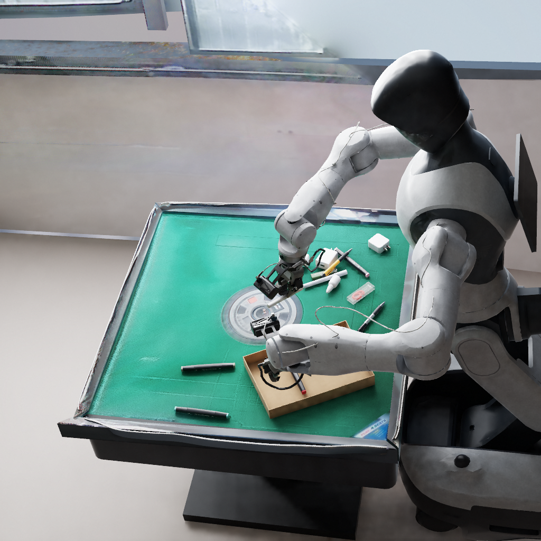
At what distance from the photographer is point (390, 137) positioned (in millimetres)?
2796

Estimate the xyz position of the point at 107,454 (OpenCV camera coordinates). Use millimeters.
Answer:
(-467, 527, 2924)

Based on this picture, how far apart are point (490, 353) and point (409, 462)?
0.529 metres

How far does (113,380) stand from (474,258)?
3.654ft

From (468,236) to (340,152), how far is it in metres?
0.513

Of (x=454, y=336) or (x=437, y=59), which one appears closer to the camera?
(x=437, y=59)

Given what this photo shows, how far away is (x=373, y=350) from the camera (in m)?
2.219

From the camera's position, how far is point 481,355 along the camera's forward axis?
9.225ft

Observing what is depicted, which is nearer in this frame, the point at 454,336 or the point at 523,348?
the point at 454,336

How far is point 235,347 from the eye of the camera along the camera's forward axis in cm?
294.5

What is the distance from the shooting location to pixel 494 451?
306.8cm

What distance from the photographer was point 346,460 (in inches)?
107.19

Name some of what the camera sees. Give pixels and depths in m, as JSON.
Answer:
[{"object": "small white charger", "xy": [374, 243], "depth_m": 3.147}, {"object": "black marker", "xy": [199, 369], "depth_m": 2.888}]

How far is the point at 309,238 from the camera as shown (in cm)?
272.4

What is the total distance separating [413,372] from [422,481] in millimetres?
975

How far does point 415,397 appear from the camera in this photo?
3385mm

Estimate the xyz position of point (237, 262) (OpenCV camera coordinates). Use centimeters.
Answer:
(-10.3, -2.6, 318.6)
